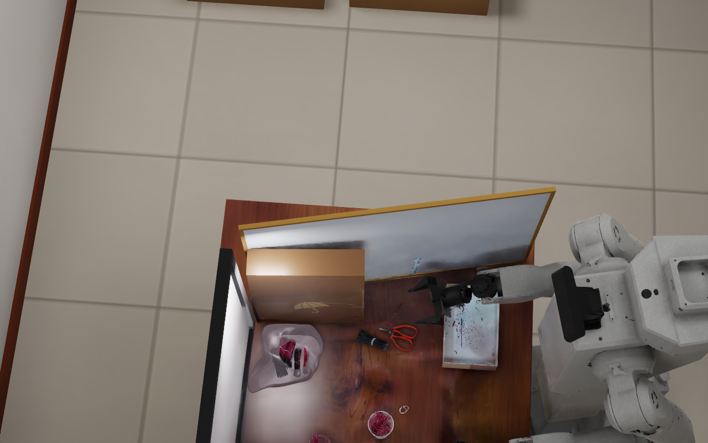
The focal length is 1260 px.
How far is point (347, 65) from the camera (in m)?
4.936
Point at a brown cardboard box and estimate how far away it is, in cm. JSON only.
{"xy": [339, 280], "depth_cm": 339.9}
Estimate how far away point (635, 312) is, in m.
3.002
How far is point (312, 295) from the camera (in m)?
3.534
